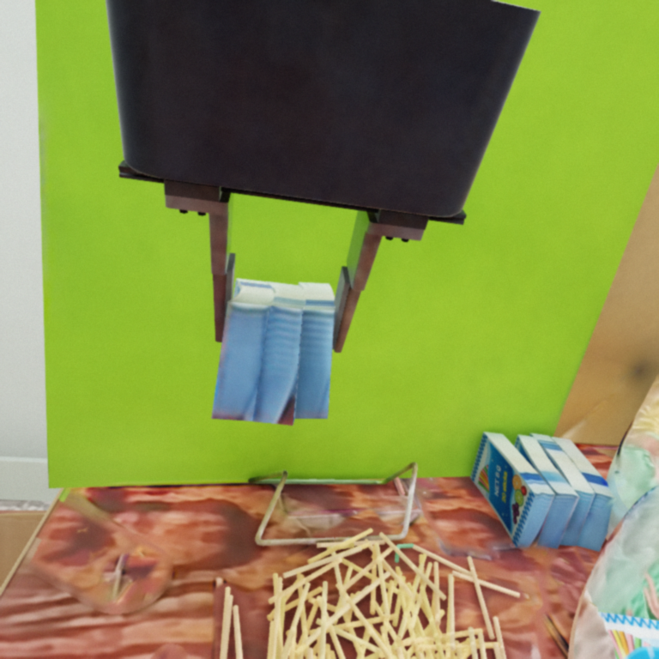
How much farther into the scene does the spot at pixel <71, 27> lie than the spot at pixel <230, 388> in cm? -> about 6.5 cm
The spot at pixel <553, 317> vs the spot at pixel <370, 214>: how much deeper into the scene is the first in cm? -> about 28.2 cm
need distance the yellow stick @ <223, 651> to the spot at pixel <71, 27>
(in cm) -> about 43.6 cm
How far off is the yellow stick @ <223, 651> from whoever took this picture in cm? -> about 32.2 cm
Camera distance of the spot at pixel <565, 458> in cm? -> about 51.7 cm
Tell me which of the spot at pixel <128, 359> and the spot at pixel <516, 383> sits nearer to the lens. -> the spot at pixel <128, 359>
